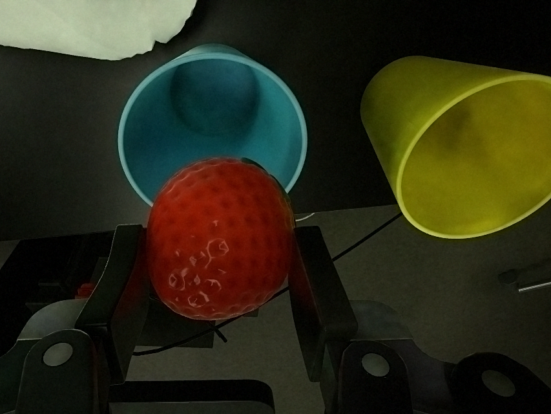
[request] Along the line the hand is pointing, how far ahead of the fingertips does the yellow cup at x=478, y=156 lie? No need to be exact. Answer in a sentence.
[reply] It's 10 centimeters.
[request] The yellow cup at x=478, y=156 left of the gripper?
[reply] no
